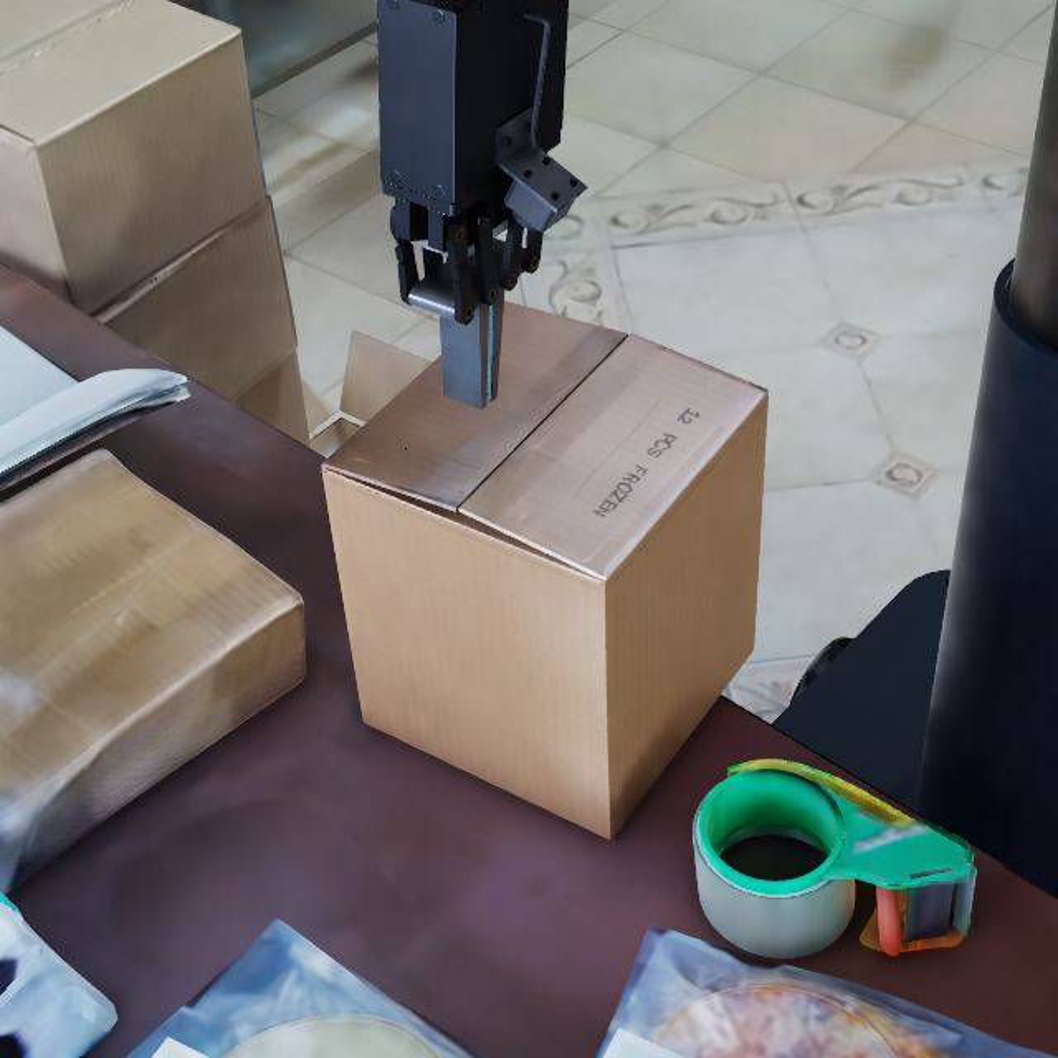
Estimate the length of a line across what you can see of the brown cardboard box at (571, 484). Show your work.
True size ≈ 26.7 cm
Endpoints: (441, 759), (642, 337)
Size in the image = sqrt((642 - 441)^2 + (759 - 337)^2) = 467 px
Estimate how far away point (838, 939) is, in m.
0.921
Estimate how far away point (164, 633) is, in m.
1.014
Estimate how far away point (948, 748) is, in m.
1.383
